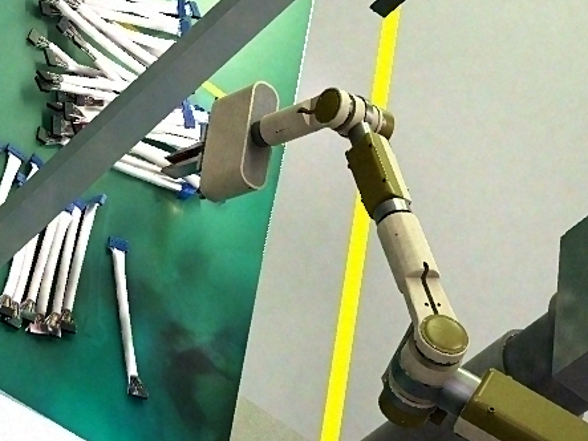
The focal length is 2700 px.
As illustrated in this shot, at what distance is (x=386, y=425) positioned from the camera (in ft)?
12.253

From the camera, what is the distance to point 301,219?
5105 millimetres

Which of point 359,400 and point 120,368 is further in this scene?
point 359,400

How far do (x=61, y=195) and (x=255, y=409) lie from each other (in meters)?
1.537

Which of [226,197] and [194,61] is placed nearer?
[194,61]

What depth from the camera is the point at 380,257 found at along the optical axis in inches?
204.99

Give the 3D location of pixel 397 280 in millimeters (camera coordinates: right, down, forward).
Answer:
(125, 73, 3262)

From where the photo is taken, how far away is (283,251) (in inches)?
197.33

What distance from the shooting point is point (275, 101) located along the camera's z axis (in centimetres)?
354.3

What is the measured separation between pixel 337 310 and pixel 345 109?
1.653 m

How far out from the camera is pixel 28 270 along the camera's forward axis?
3.347 meters

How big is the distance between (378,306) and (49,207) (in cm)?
251.3

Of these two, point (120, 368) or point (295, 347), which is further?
point (295, 347)

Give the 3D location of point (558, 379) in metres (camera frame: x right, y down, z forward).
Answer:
(0.335, 0.201, 3.430)

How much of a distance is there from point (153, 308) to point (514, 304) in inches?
80.20

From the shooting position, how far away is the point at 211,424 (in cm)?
343.3

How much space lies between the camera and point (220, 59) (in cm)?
249.2

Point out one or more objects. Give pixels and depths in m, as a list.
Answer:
- harness (121, 39): 3.709 m
- white cable (121, 247): 3.488 m
